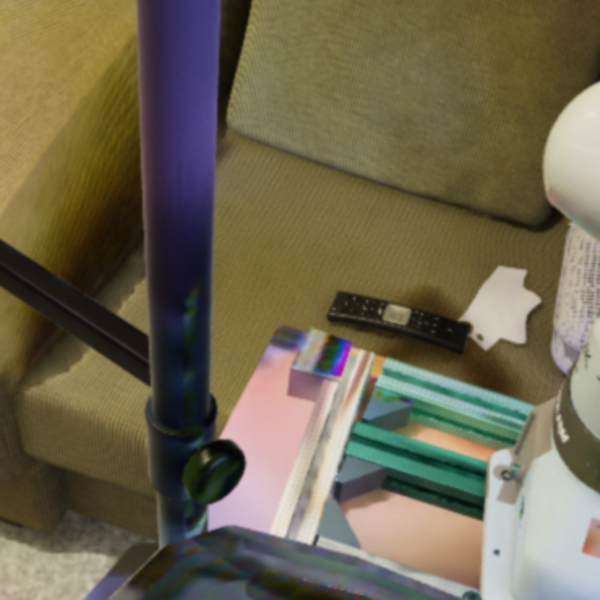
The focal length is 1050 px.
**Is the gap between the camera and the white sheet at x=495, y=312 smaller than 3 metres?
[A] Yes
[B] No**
[A]

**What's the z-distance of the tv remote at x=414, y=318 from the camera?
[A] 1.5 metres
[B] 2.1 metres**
[A]

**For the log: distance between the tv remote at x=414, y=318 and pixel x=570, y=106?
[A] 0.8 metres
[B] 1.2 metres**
[A]

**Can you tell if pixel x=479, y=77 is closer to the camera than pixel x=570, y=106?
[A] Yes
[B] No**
[B]

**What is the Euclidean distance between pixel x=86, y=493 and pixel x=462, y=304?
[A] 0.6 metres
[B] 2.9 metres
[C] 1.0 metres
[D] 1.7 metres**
[A]

